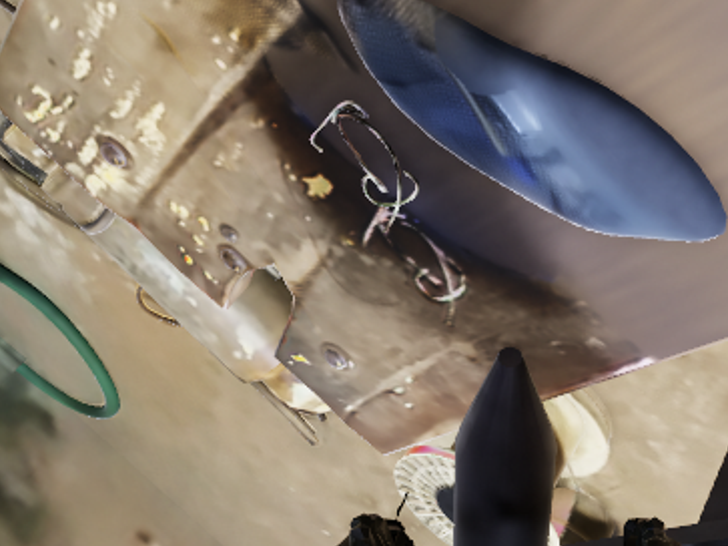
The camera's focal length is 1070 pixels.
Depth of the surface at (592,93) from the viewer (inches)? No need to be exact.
14

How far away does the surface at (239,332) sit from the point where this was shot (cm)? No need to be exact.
135

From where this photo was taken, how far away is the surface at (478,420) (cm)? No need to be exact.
9

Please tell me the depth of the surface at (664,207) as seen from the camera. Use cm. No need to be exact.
37

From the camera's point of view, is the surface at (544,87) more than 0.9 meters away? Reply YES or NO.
NO

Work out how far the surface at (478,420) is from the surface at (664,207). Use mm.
296

